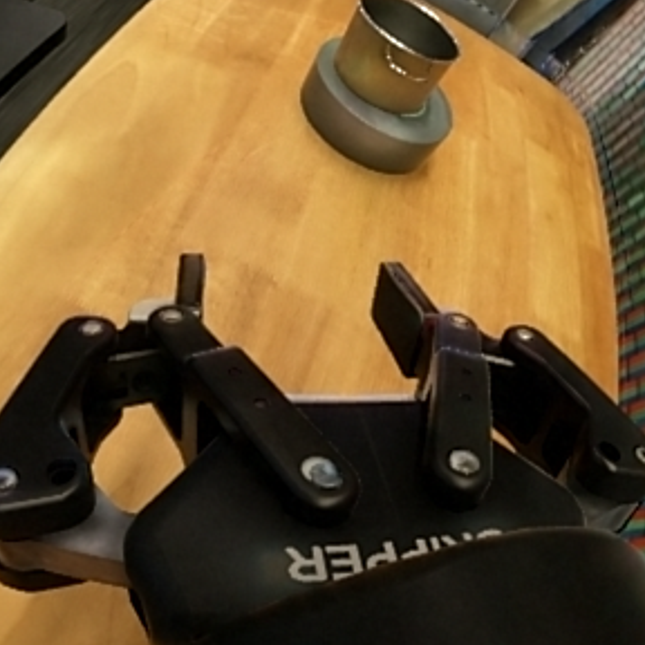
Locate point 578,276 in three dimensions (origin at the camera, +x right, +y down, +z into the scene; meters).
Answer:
(0.286, -0.047, 0.521)

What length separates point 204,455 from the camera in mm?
84

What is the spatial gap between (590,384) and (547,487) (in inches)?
1.56

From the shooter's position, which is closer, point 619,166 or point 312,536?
point 312,536

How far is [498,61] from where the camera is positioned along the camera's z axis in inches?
26.06

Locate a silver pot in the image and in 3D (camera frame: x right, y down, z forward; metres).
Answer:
(404,54), at (0.072, -0.201, 0.357)

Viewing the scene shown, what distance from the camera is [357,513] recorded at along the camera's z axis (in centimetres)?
7.8

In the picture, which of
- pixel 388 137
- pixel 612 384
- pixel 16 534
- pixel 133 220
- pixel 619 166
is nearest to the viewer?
pixel 16 534

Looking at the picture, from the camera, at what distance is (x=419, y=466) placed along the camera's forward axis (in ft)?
0.29

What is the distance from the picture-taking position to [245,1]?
48.9cm

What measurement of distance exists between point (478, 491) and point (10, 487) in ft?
0.24

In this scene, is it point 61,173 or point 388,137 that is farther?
point 388,137

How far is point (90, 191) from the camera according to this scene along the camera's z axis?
32.5 cm

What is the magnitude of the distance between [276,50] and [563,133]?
16.97 inches

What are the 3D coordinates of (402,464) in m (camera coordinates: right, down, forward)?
(0.015, 0.025, 0.089)

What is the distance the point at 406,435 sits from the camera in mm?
96

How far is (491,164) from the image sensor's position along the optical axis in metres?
0.53

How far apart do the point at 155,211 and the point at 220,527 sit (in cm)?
30.8
